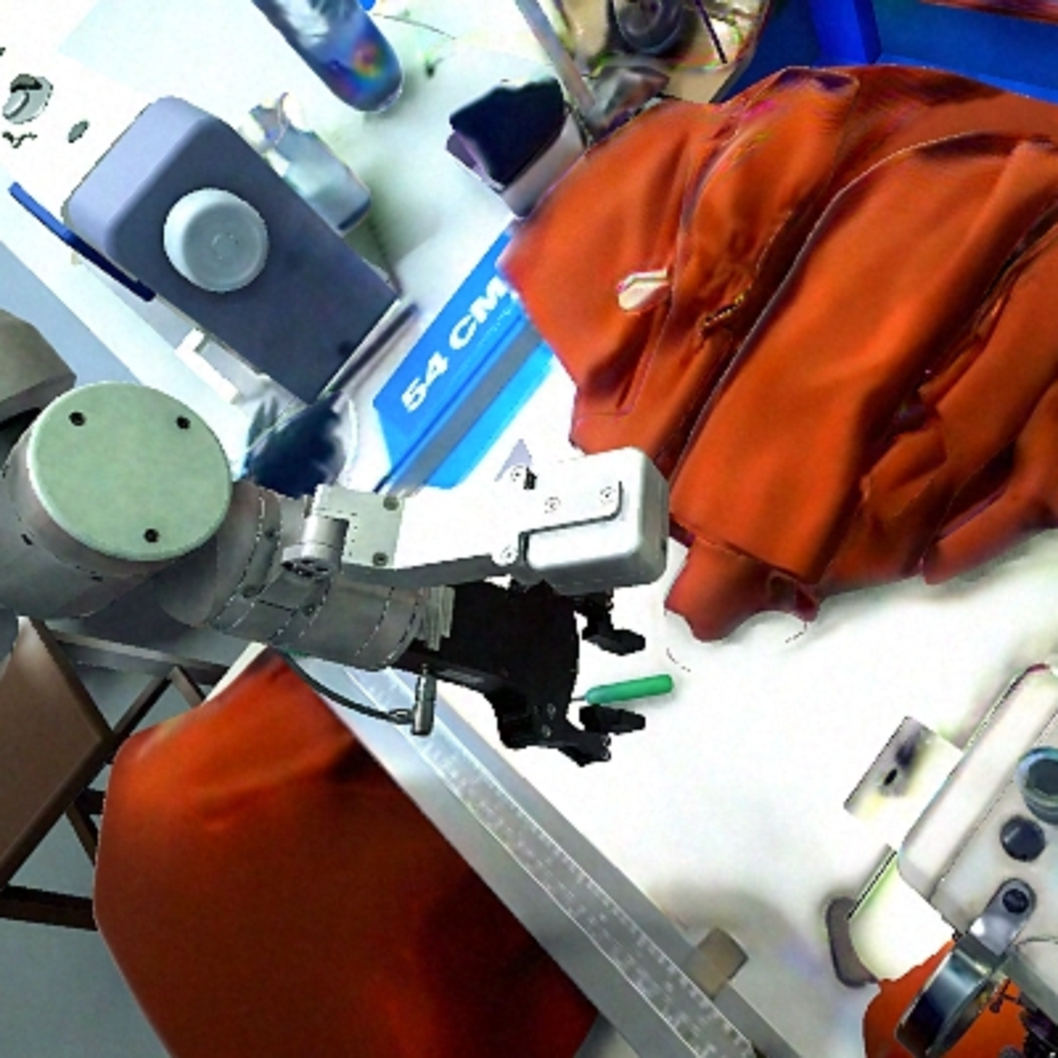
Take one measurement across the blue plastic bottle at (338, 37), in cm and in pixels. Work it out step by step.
Actual span ≈ 7.6 cm
Edges: (307, 65), (367, 13)
Span in the image = √((367 − 307)² + (65 − 13)²) = 79 px
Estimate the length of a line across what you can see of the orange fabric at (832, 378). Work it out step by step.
Actual span ≈ 28.9 cm
Edges: (726, 550), (987, 129)
Span in the image = √((987 − 726)² + (550 − 129)²) = 495 px
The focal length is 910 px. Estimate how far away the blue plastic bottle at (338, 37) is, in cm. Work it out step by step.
Distance = focal length × actual span ÷ span in the image = 910 × 7.6 ÷ 79 = 87.5 cm
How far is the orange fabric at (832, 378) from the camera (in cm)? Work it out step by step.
Distance = focal length × actual span ÷ span in the image = 910 × 28.9 ÷ 495 = 53.1 cm
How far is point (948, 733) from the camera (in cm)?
48.4
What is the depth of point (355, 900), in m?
0.799
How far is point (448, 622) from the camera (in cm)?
39.1
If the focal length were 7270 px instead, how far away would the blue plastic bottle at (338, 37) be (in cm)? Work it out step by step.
Distance = focal length × actual span ÷ span in the image = 7270 × 7.6 ÷ 79 = 699.4 cm
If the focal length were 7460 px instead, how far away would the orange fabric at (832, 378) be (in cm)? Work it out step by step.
Distance = focal length × actual span ÷ span in the image = 7460 × 28.9 ÷ 495 = 435.5 cm
